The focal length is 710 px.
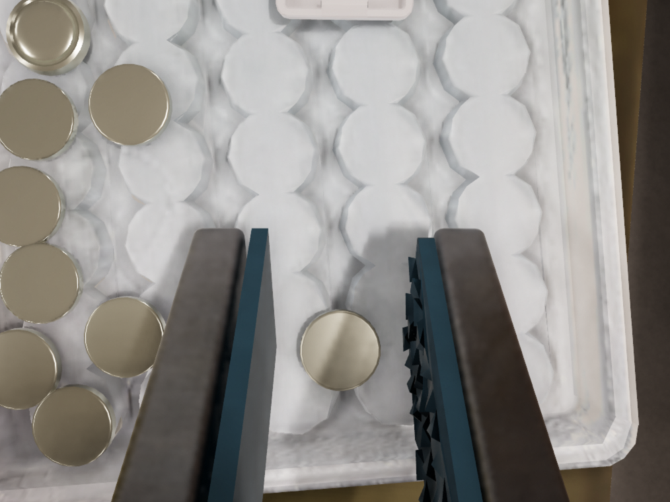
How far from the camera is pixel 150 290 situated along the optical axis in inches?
4.08

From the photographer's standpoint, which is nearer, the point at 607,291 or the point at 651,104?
the point at 607,291

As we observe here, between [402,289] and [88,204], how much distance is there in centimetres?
4.8

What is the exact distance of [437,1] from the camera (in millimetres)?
105

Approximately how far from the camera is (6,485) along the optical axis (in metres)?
0.101

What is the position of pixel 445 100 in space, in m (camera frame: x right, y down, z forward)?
(0.016, -0.022, 0.107)

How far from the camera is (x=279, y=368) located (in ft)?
0.340

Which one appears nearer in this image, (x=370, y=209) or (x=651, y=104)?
(x=370, y=209)

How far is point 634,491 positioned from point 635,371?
0.093m

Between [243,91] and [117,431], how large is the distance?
0.054m

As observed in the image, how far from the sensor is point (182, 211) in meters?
0.103

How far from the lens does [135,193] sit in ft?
0.338

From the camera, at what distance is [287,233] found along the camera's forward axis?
103 mm

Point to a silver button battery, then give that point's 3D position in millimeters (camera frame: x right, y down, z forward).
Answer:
(39, 110), at (-41, -20, 100)

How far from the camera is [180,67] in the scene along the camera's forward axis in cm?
10.3

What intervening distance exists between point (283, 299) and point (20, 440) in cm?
4.6

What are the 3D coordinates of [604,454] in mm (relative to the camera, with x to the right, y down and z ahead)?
(38, 28, 99)
